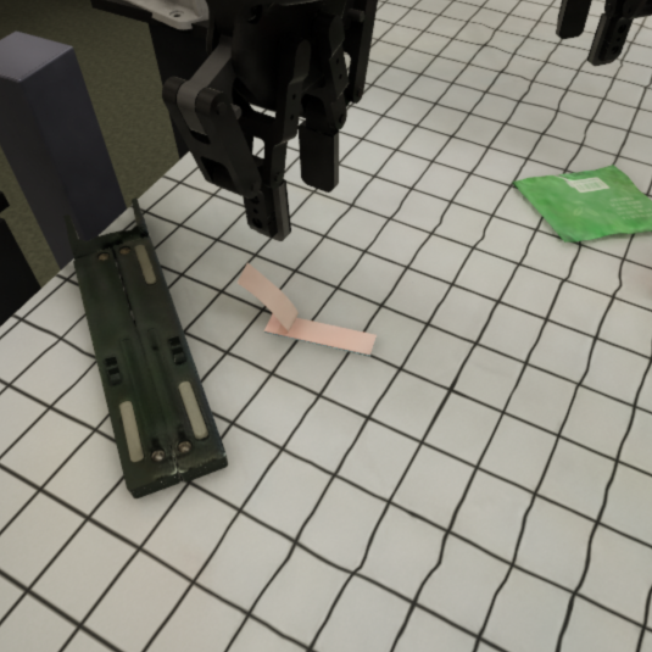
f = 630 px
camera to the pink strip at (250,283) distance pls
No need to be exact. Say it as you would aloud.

seventeen inches

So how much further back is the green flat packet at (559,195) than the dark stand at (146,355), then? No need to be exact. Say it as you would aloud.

five inches

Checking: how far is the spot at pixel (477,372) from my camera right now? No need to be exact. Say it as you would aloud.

seventeen inches

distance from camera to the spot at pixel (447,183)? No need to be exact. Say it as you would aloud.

twenty-two inches

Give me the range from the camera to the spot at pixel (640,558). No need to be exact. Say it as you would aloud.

fourteen inches

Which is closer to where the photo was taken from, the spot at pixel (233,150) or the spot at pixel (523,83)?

the spot at pixel (233,150)

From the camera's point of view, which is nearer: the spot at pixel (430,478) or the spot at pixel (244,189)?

the spot at pixel (244,189)

